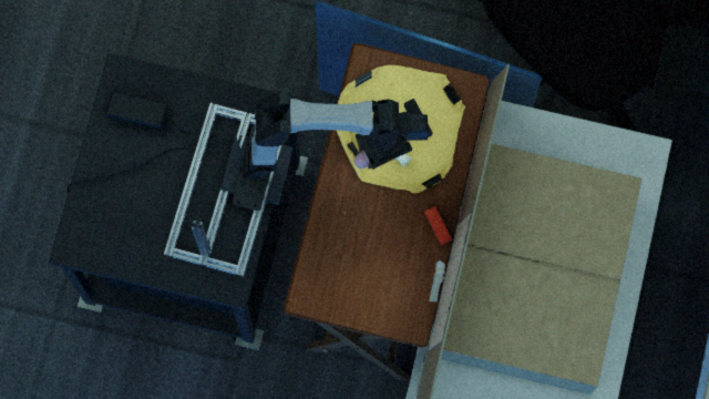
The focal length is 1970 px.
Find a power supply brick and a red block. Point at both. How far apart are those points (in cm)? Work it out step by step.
Power supply brick: pixel (123, 101), depth ≈ 465.7 cm
Red block: pixel (439, 224), depth ≈ 454.2 cm
Gap in the image plane ≈ 79.7 cm
Depth gap = 465.7 − 454.2 = 11.5 cm
Total distance = √(gap in the image plane² + depth gap²) = √(79.7² + 11.5²) = 80.5 cm
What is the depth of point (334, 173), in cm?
458.5
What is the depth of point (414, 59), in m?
4.65
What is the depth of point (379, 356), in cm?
495.3
